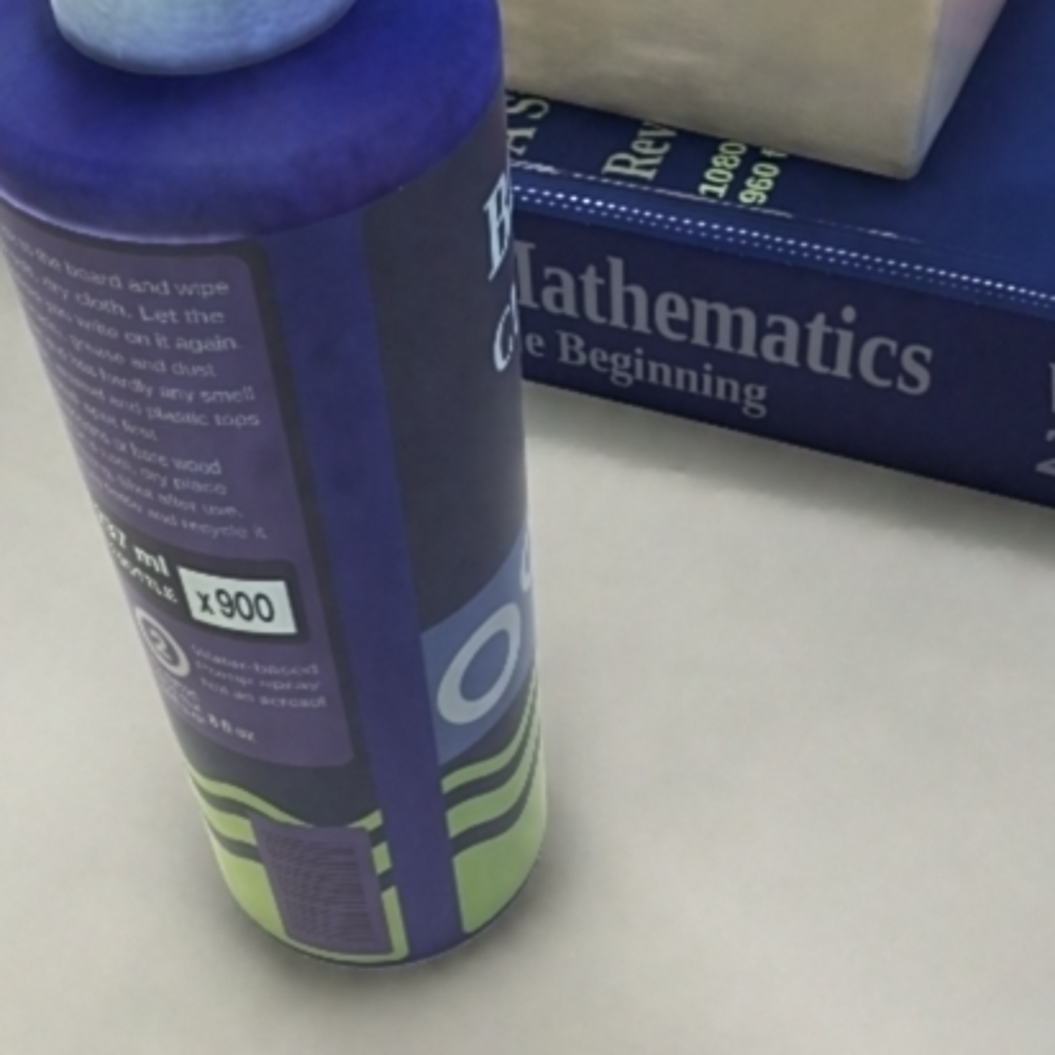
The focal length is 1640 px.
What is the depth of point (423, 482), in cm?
16.6
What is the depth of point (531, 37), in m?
0.287
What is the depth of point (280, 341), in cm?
14.6
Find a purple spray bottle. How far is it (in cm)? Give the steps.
Location: (346, 487)
Edge pixels: (13, 285), (514, 256)
Apparent size = sqrt((514 - 13)^2 + (285 - 256)^2) = 502 px
Physical size: about 4.7 cm
Depth = focal length * physical size / apparent size = 1640 * 4.7 / 502 = 15.4 cm
